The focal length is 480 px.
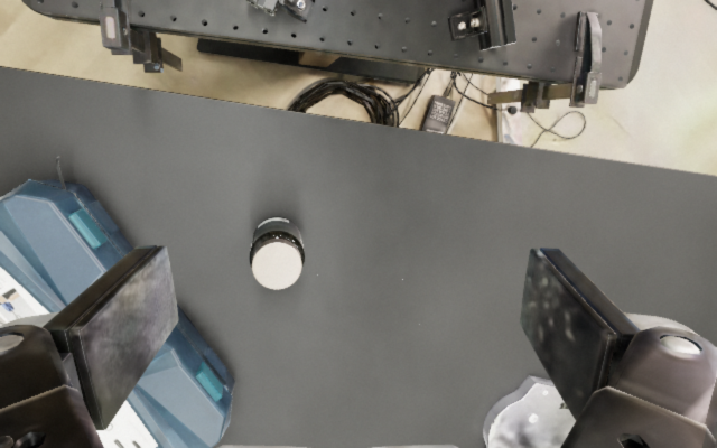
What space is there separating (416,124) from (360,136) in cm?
78.9

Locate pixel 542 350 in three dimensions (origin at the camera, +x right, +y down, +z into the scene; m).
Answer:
(0.040, 0.027, 0.103)

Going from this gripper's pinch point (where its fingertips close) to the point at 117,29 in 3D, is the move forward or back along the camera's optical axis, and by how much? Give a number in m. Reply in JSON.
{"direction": "forward", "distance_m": 0.313}

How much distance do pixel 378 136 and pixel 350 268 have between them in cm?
18.4

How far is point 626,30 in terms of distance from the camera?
560 millimetres

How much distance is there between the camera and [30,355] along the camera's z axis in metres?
0.07

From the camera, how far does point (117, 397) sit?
0.293 feet

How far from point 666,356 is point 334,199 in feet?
1.89

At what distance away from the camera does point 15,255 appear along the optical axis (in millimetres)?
500

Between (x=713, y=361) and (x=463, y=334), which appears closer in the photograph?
(x=713, y=361)

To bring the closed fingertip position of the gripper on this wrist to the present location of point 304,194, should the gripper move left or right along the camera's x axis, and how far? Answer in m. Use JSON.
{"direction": "left", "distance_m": 0.069}

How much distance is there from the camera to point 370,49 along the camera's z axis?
515 millimetres

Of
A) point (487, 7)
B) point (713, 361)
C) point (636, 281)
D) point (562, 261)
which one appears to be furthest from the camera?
point (636, 281)

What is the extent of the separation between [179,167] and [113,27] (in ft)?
0.62

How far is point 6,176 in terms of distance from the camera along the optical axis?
56.4 cm

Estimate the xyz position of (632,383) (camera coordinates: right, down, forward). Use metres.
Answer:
(0.036, 0.021, 0.062)

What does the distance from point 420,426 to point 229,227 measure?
1.387 ft

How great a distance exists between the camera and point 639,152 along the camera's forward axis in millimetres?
1511

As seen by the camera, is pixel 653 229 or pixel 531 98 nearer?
pixel 531 98

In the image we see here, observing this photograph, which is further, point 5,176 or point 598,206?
point 598,206

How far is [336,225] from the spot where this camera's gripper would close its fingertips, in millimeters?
516

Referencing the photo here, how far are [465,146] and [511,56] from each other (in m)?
0.14

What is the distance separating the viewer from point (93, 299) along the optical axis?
87 millimetres

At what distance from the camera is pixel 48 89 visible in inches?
21.67

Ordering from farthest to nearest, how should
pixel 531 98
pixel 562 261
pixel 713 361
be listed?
pixel 531 98, pixel 562 261, pixel 713 361

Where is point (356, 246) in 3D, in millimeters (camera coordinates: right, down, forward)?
(-2, 32, 655)

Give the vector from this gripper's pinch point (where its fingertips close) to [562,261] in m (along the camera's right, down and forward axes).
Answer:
(0.047, -0.002, -0.024)
